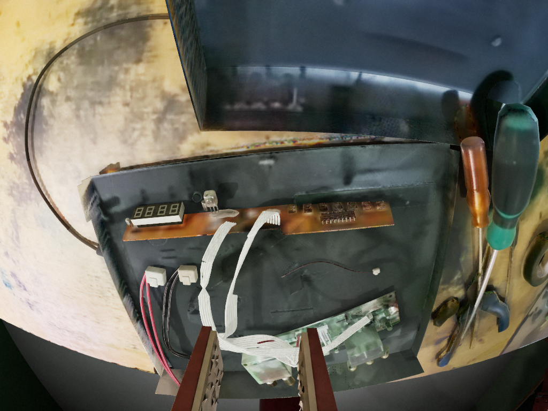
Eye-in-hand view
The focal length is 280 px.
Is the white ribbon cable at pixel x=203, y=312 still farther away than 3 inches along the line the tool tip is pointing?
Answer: no
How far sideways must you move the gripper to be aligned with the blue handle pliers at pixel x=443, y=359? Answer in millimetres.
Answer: right 211 millimetres
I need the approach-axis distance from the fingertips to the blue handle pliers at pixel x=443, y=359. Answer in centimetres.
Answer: 10.3 centimetres
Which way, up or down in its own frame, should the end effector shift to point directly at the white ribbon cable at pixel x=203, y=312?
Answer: down
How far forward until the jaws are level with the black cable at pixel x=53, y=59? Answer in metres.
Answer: 0.105 metres
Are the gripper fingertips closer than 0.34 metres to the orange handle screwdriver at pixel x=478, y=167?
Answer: yes
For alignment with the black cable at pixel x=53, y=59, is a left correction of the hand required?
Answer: yes
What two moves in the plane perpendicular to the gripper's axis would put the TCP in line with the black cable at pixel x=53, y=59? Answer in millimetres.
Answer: left 167 millimetres, up 142 millimetres
